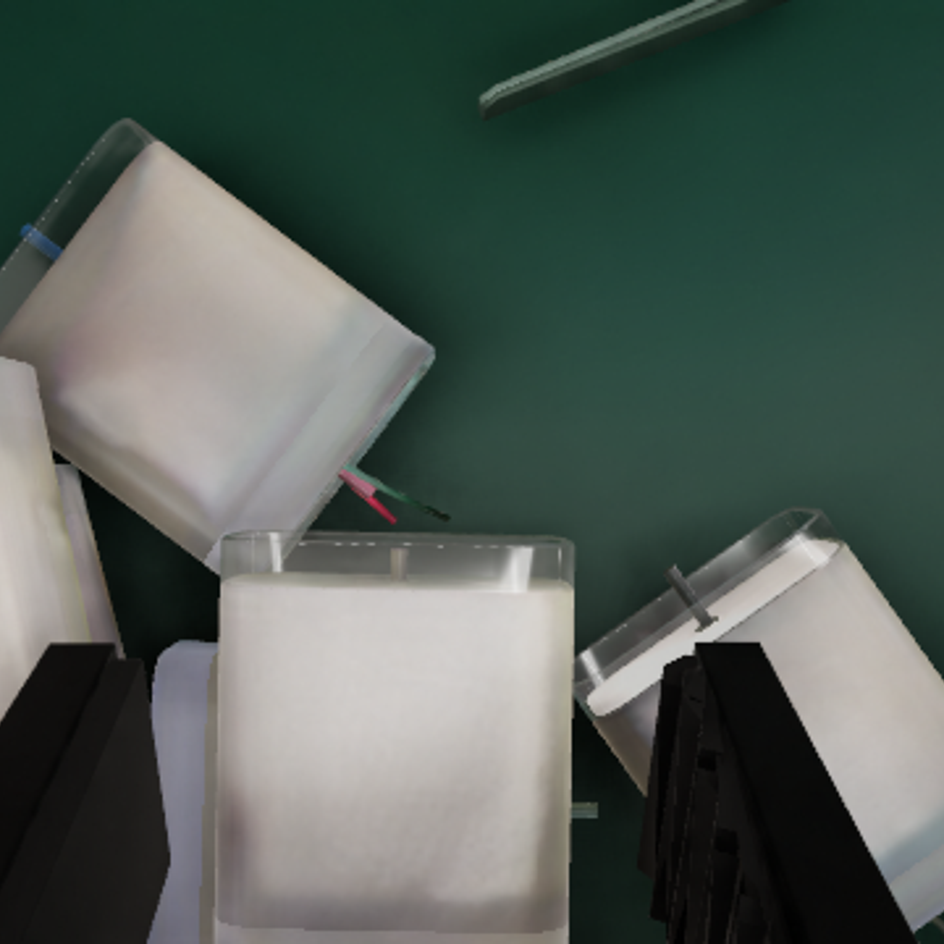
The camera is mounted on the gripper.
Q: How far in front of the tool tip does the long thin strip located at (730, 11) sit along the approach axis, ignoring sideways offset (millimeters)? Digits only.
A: 75
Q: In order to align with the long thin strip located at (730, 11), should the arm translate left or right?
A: right
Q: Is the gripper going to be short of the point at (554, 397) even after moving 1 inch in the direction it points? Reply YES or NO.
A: YES
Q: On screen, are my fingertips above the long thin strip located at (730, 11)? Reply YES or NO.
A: NO
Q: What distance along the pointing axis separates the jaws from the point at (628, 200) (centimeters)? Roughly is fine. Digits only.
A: 7
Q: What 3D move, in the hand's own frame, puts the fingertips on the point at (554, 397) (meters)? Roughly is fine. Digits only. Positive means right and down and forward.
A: [+0.02, -0.02, +0.06]
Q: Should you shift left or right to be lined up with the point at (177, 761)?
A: left
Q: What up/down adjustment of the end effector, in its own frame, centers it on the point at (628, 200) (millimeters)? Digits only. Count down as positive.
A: -44
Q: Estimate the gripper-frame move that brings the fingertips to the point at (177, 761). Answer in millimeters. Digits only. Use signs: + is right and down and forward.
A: [-30, +18, +21]
